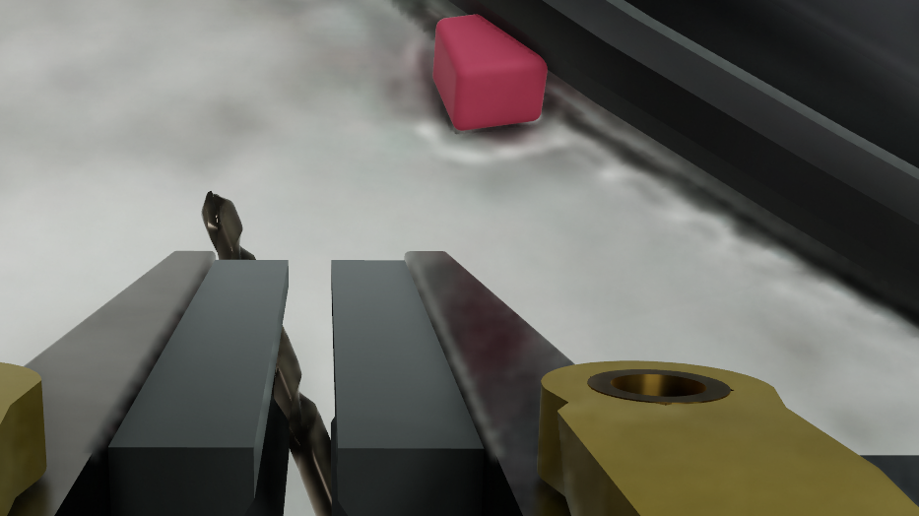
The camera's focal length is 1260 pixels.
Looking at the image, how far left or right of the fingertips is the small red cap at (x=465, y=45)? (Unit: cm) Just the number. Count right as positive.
2.8
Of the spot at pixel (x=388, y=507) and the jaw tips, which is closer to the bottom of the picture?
the spot at pixel (x=388, y=507)
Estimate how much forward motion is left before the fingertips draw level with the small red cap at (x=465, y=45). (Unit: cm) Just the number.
12.5
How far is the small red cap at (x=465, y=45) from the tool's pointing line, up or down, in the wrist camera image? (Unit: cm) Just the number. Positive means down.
-3.3
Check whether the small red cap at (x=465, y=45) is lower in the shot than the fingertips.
no
